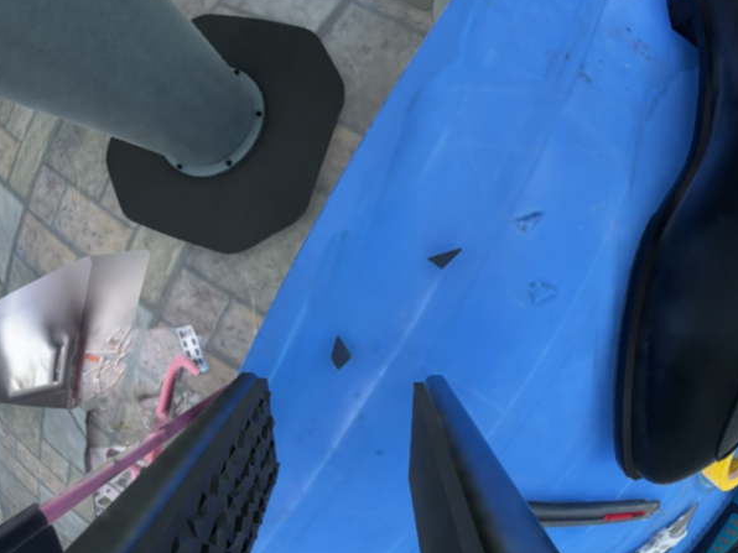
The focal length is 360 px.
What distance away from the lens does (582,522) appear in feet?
0.435

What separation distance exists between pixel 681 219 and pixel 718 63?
0.266 ft

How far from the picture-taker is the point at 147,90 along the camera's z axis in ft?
0.922

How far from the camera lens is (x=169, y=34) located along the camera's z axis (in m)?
0.260

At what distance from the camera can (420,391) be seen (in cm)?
6.4

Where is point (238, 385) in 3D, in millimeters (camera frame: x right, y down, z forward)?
(-24, 20, 63)

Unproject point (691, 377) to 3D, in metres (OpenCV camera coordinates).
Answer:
(0.112, 0.036, 0.088)

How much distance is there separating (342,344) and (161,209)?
24.21 inches

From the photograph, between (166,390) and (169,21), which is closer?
(169,21)

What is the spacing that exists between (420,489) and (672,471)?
0.120 metres

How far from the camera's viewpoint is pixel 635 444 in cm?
11.0

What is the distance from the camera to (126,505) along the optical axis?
0.027 meters

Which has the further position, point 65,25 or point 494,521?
point 65,25

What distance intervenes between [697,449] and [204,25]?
848 mm

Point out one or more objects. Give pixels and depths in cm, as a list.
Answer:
- folding utility knife (656, 548): 13.9 cm
- white perforated strip (192, 343): 64.7 cm

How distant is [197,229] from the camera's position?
0.595 meters

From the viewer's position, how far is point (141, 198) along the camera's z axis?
0.586 m

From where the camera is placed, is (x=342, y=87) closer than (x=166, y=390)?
No
